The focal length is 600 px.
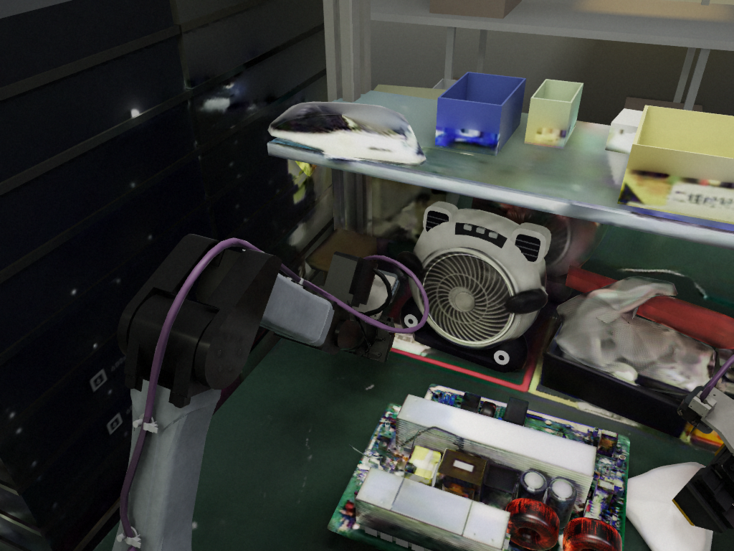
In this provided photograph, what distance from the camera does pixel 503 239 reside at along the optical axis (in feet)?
2.989

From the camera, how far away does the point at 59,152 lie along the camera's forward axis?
0.875 metres

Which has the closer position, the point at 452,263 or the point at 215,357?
the point at 215,357

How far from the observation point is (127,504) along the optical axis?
1.658 feet

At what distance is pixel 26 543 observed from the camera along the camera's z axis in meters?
1.073

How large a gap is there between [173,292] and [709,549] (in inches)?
26.89

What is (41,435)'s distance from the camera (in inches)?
37.77

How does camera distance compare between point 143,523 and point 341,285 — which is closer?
point 143,523

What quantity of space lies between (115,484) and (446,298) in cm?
73.1

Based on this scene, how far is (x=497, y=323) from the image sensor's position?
950mm

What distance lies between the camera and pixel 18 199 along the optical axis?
0.830m

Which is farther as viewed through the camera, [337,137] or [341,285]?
[337,137]

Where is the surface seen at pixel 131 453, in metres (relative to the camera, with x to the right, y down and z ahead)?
(-0.200, 0.150, 0.513)

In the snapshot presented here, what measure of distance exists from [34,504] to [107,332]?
29.3cm

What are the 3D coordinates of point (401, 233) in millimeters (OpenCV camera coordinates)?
(74, -91, 1309)

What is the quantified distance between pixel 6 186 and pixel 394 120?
534mm

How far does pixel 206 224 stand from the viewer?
4.078 feet
